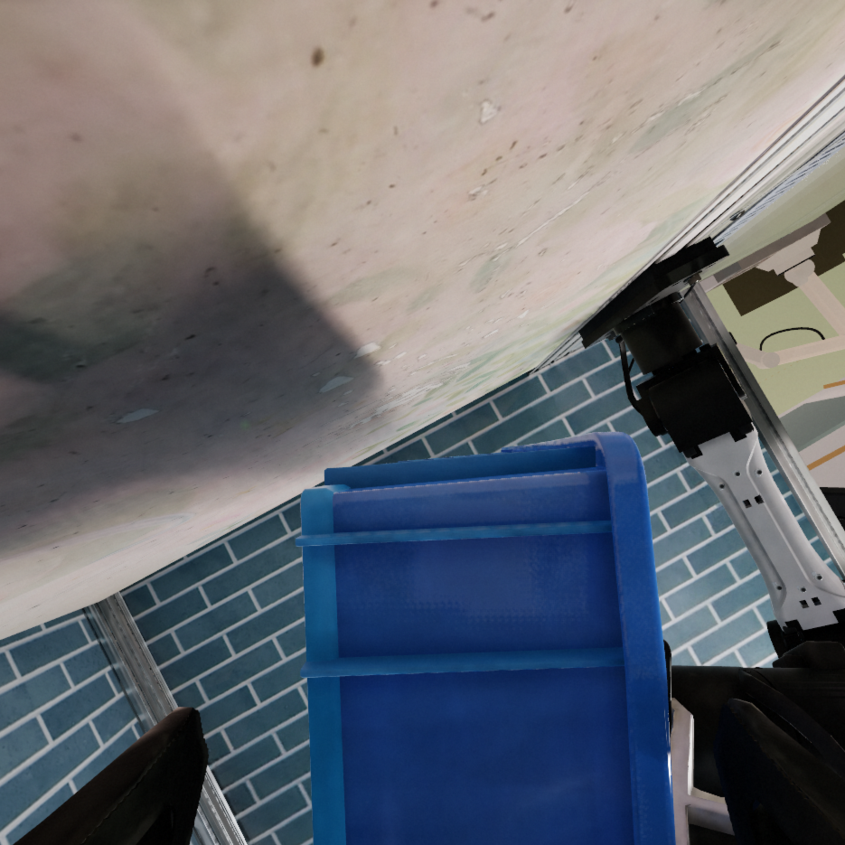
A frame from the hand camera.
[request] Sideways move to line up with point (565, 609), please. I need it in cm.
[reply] 1.9 cm right, roughly.
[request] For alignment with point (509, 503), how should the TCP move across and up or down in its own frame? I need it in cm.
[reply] It's 0.9 cm right and 3.9 cm up in the gripper's frame.
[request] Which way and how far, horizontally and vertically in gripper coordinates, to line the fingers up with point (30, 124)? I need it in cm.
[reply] Move 5.3 cm left and 9.7 cm up.
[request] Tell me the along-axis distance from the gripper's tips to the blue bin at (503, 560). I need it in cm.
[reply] The blue bin at (503, 560) is 1.0 cm ahead.
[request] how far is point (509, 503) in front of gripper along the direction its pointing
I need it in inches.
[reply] Around 0.6 in forward.
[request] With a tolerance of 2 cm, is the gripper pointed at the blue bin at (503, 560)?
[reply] No
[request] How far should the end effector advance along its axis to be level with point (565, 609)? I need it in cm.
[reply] I'd say 0.6 cm.
